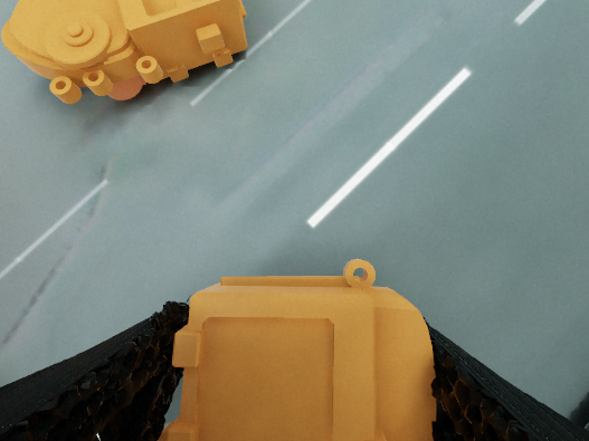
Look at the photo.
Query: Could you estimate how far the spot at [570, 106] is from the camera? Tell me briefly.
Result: Looks like 0.141 m.
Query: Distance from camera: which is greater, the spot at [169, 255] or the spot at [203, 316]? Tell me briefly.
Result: That would be the spot at [169, 255].
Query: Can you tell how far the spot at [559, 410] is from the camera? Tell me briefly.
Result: About 0.121 m from the camera.
